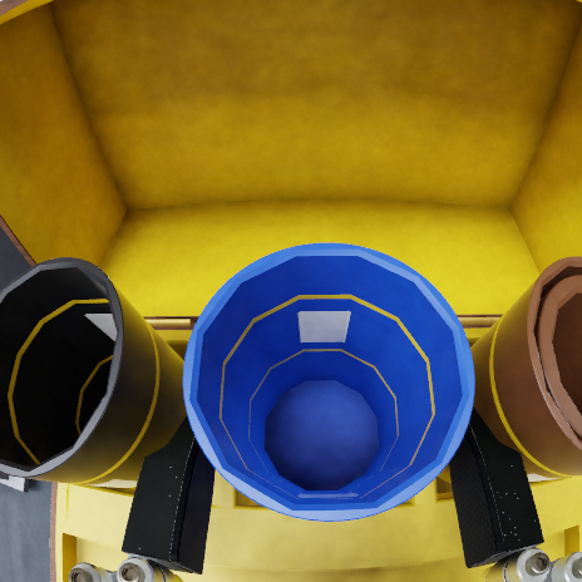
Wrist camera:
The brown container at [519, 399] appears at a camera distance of 2.9 inches.
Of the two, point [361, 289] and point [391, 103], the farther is point [391, 103].
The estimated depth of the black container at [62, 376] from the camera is 4.9 inches.
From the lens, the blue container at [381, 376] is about 5.3 inches away.
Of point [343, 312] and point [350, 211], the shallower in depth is point [343, 312].
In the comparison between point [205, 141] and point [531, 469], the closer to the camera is point [531, 469].
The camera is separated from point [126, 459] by 3.4 inches.
